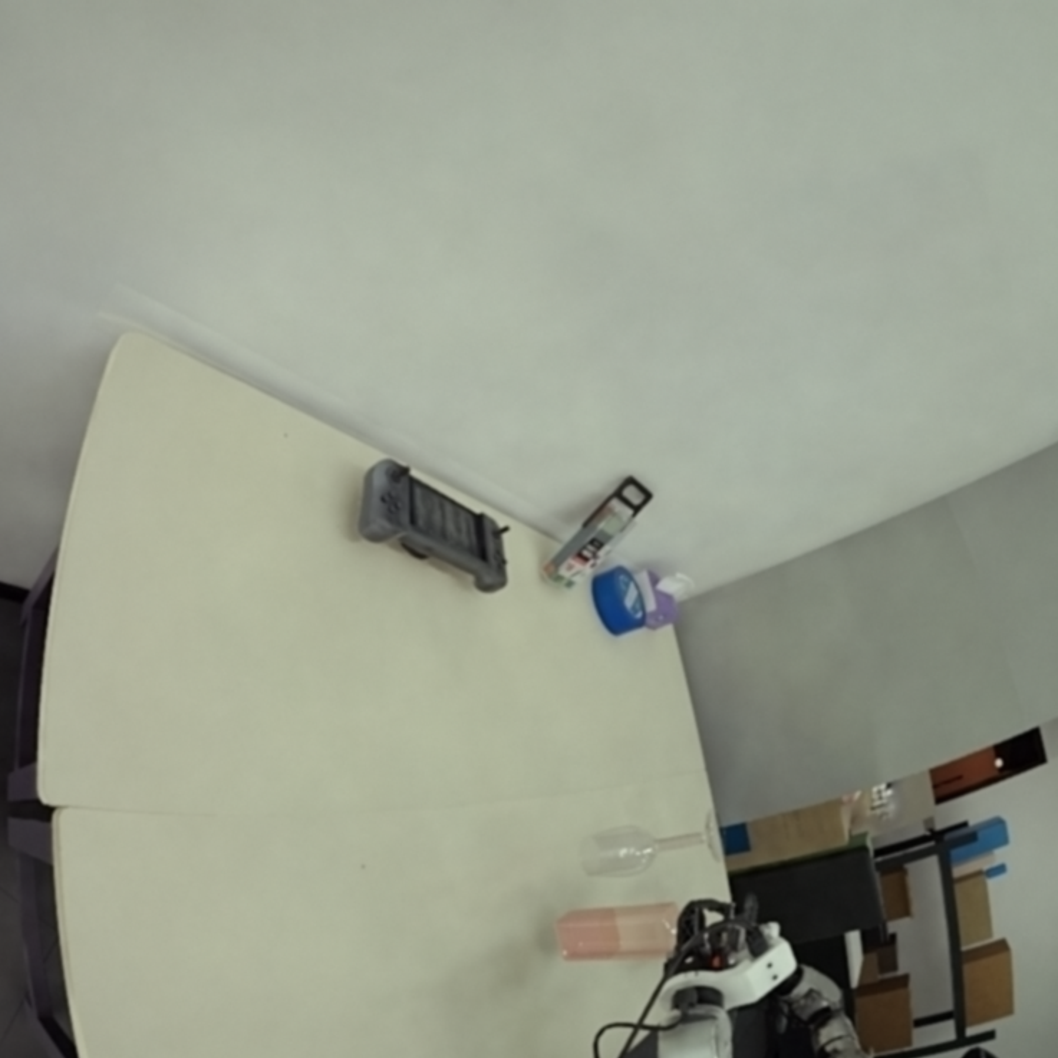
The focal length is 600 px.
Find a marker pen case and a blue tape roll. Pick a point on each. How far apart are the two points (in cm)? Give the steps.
Marker pen case: pixel (615, 523), depth ~ 84.8 cm
Blue tape roll: pixel (615, 609), depth ~ 98.3 cm
Gap in the image plane ~ 14.1 cm
Depth gap = 98.3 - 84.8 = 13.5 cm
Total distance = sqrt(gap in the image plane**2 + depth gap**2) = sqrt(14.1**2 + 13.5**2) = 19.5 cm
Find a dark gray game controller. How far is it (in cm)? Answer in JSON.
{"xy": [467, 537], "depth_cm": 66.5}
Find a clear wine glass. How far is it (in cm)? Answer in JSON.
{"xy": [609, 849], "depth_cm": 66.6}
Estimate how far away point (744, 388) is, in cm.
67.6
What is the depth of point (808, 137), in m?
0.363
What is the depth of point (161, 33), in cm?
23.6
